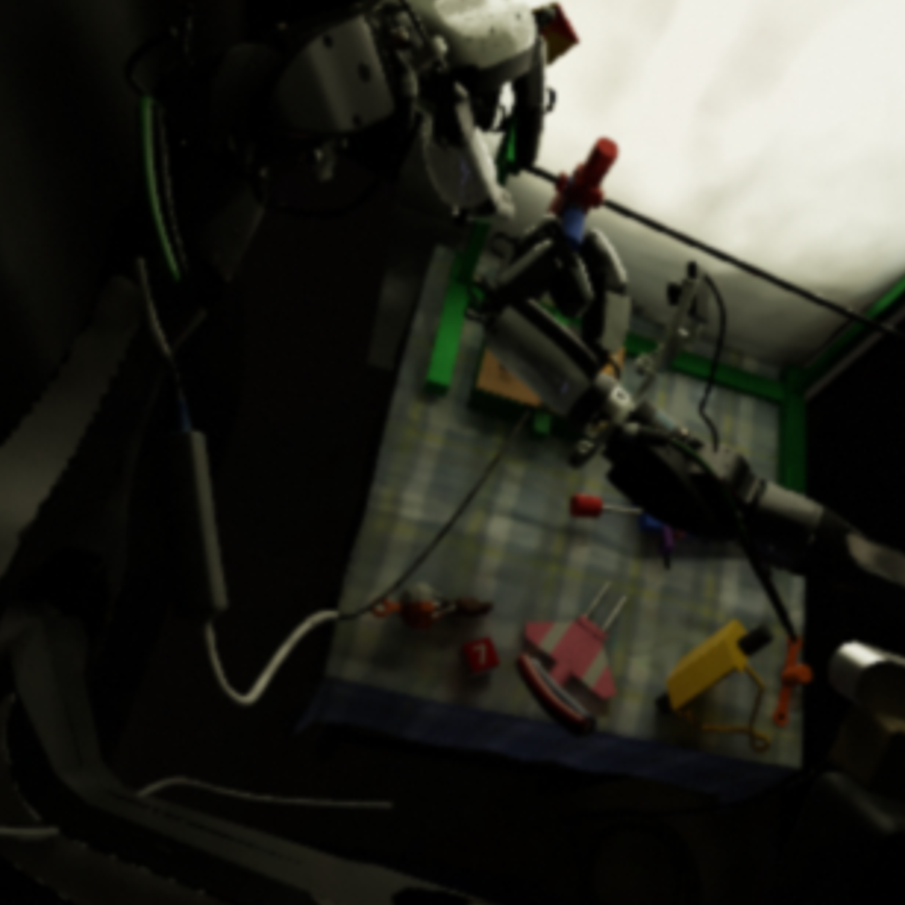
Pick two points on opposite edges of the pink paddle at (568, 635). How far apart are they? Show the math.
True span ≈ 8.3 cm
Endpoints: (526, 630), (604, 640)
Apparent span = sqrt((604 - 526)^2 + (640 - 630)^2) = 79 px
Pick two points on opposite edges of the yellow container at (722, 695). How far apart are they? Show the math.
True span ≈ 10.2 cm
Endpoints: (709, 731), (746, 632)
Apparent span = sqrt((746 - 709)^2 + (731 - 632)^2) = 106 px
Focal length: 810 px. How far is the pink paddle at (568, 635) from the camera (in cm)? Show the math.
Distance from the camera = focal length * true span / apparent span = 810 * 8.3 / 79 = 85.1 cm
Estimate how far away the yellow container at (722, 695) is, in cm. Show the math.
Distance from the camera = focal length * true span / apparent span = 810 * 10.2 / 106 = 77.9 cm
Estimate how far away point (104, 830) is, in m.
0.339
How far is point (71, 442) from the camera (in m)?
0.365
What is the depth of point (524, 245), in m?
0.644
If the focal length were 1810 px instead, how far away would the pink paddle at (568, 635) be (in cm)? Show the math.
Distance from the camera = focal length * true span / apparent span = 1810 * 8.3 / 79 = 190.2 cm
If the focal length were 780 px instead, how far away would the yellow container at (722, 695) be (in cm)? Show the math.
Distance from the camera = focal length * true span / apparent span = 780 * 10.2 / 106 = 75.1 cm
